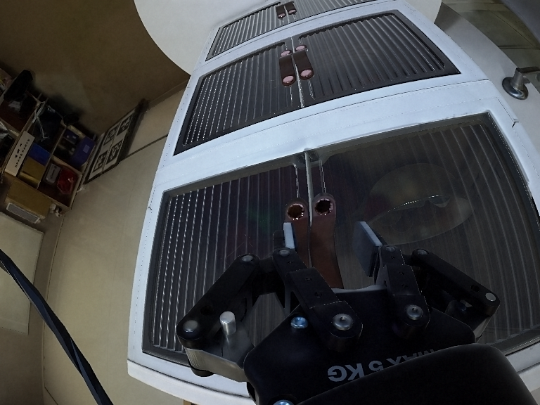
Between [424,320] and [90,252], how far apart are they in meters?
1.579

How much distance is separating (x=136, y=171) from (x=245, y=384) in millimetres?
1334

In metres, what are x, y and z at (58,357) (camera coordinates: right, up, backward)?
(-1.422, -1.044, -0.954)

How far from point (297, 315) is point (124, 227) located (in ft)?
4.025

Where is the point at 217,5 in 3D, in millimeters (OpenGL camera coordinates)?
(-148, 555, -521)

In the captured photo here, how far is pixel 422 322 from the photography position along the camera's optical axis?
6.0 centimetres

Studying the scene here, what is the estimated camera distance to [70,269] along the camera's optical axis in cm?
121.4

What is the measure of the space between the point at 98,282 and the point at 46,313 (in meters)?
1.300

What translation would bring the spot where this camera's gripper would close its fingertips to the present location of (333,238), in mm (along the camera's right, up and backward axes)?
(8, -3, -1)

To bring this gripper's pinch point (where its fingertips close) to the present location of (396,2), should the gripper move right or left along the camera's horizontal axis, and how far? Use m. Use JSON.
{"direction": "right", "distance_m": 0.189}

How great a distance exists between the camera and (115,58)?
1247 mm

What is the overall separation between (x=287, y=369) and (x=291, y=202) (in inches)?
6.30

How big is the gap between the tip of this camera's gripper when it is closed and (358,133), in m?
0.108

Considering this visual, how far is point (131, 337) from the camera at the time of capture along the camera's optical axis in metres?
0.226

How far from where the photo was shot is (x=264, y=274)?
0.369 ft

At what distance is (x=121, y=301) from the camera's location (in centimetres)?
86.6

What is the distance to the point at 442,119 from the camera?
17.7cm

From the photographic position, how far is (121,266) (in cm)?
95.6

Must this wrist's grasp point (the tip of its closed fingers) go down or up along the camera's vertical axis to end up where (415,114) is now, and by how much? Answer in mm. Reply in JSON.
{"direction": "up", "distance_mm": 107}

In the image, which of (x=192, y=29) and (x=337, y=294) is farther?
(x=192, y=29)

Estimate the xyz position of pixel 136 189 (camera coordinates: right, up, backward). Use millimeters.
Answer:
(-699, 68, -1148)

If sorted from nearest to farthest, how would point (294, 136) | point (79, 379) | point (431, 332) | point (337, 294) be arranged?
point (431, 332) < point (337, 294) < point (294, 136) < point (79, 379)

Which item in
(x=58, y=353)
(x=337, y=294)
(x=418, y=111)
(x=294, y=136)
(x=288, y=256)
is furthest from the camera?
(x=58, y=353)

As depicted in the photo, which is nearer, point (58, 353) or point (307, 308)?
point (307, 308)

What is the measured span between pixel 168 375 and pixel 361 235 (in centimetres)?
22.5

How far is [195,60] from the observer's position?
68.8 centimetres
